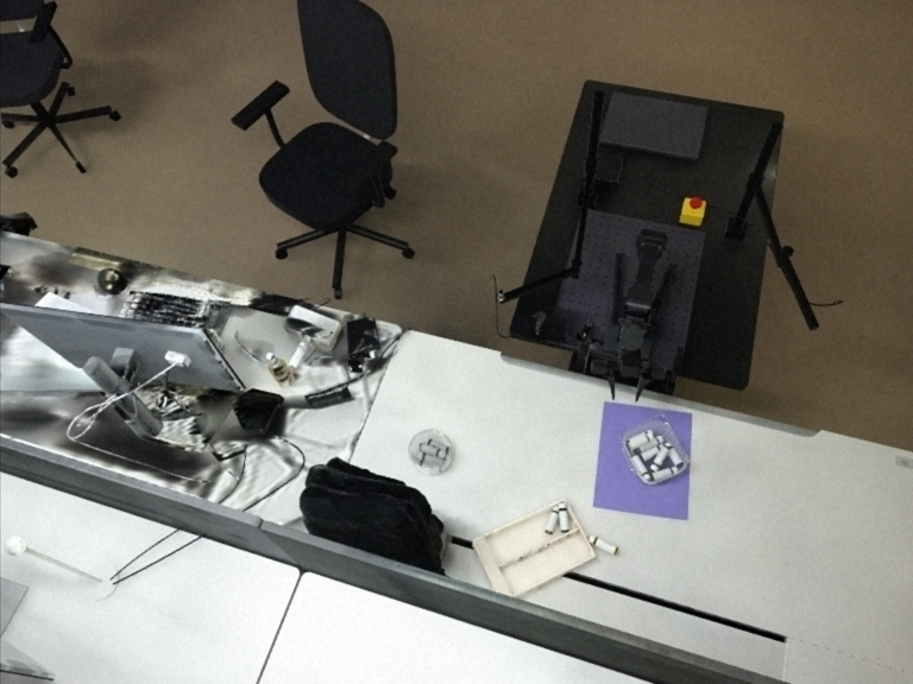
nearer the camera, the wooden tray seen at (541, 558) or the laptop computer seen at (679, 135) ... wooden tray
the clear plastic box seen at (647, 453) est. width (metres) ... 0.17
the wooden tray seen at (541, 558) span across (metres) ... 0.19
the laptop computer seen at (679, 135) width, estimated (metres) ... 0.34
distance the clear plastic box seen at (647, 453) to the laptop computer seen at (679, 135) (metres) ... 1.22
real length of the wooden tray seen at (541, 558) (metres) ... 0.29
